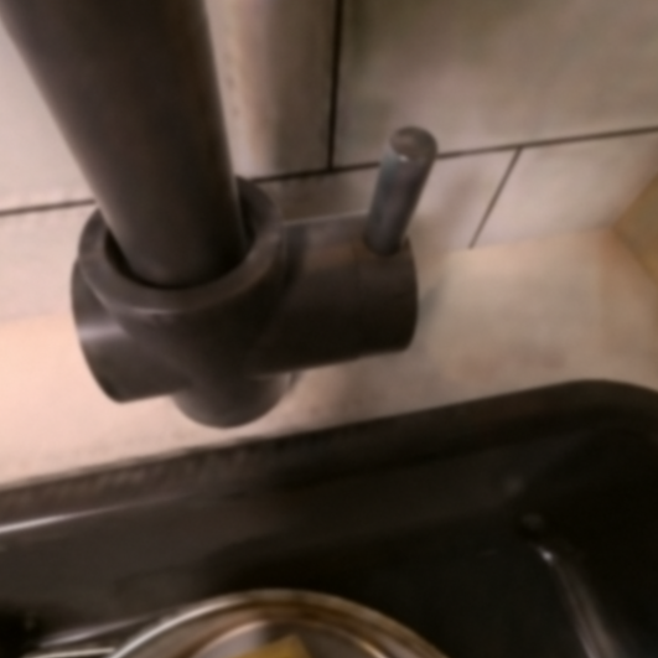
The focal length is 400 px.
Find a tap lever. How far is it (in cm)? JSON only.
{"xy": [376, 228], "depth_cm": 6.9}
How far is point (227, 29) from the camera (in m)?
0.068
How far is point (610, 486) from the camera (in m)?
0.116
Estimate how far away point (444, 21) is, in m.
0.073
